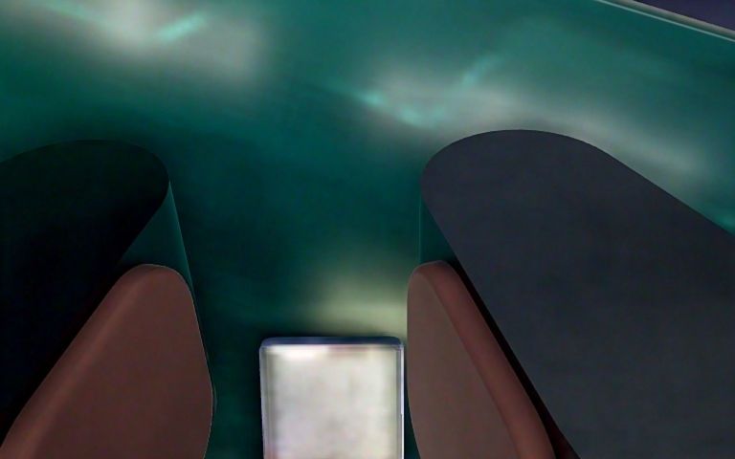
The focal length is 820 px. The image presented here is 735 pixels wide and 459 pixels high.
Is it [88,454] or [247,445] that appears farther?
[247,445]

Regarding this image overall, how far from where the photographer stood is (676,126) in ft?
0.353

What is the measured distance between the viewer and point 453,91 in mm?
107

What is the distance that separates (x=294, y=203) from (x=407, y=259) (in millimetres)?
17

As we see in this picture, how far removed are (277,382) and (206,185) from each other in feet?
0.093

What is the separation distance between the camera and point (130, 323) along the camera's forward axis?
0.070m

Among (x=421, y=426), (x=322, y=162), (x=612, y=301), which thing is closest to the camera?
(x=612, y=301)

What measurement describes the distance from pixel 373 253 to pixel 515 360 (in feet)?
0.168

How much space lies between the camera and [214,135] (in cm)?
10.8

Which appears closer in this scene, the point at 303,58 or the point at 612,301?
the point at 612,301

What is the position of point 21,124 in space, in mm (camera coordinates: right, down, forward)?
(-46, -14, 108)

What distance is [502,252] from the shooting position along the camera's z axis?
7.1 centimetres

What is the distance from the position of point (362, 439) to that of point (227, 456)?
21 mm

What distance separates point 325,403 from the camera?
112 mm

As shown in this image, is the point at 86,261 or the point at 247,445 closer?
the point at 86,261

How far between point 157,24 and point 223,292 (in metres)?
0.037

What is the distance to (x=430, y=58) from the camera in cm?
10.6

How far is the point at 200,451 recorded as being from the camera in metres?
0.090

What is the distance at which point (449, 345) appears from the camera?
7.0 cm

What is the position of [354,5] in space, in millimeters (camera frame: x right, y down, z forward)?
(-2, -29, 104)

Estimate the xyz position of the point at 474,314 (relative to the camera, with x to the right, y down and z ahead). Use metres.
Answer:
(0.009, 0.007, 0.067)

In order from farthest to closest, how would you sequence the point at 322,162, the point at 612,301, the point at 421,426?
the point at 322,162 → the point at 421,426 → the point at 612,301

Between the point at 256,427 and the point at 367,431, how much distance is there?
17 millimetres
